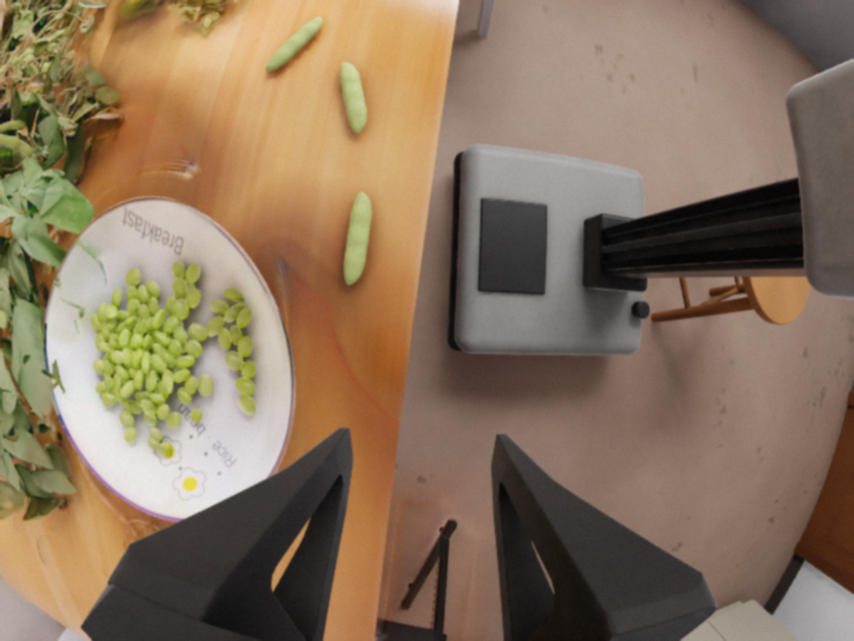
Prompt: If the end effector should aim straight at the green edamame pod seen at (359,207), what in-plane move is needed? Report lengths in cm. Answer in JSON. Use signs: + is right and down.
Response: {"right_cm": -4.1, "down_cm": -5.4}

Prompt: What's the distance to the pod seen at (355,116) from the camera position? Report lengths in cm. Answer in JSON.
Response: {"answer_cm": 20.5}

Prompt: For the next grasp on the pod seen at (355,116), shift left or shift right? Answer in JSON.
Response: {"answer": "left"}

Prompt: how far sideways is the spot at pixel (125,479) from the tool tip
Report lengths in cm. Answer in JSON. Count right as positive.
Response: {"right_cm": -21.5}

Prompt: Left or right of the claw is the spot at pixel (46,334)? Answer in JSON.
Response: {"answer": "left"}

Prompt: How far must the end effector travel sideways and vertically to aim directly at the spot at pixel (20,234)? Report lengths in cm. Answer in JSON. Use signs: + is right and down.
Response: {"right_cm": -26.2, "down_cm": -7.5}

